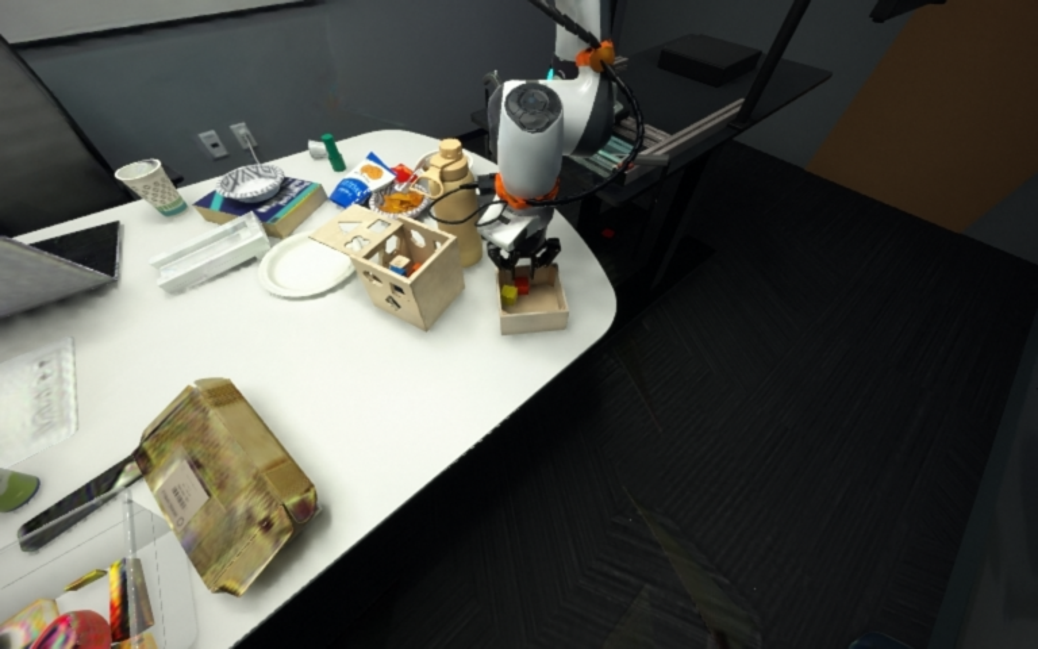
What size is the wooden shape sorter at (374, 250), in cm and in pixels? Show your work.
Actual size ≈ 29.3 cm
Edge pixels: (323, 225), (459, 293)
Size in the image = √((459 − 323)² + (293 − 225)²) = 152 px
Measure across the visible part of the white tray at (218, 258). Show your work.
Actual size ≈ 10.1 cm
Edge pixels: (200, 235), (218, 274)
Size in the image = √((218 − 200)² + (274 − 235)²) = 43 px
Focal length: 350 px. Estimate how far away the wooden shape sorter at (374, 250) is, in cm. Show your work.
Depth = focal length × actual size ÷ size in the image = 350 × 29.3 ÷ 152 = 67.5 cm
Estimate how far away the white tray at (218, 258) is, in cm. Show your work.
Depth = focal length × actual size ÷ size in the image = 350 × 10.1 ÷ 43 = 82.2 cm
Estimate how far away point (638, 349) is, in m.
1.55
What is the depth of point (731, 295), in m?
1.75
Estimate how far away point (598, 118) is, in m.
0.48
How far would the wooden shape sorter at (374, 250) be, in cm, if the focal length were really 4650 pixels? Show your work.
Depth = focal length × actual size ÷ size in the image = 4650 × 29.3 ÷ 152 = 896.3 cm
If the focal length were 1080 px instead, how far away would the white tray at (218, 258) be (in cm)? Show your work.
Depth = focal length × actual size ÷ size in the image = 1080 × 10.1 ÷ 43 = 253.7 cm
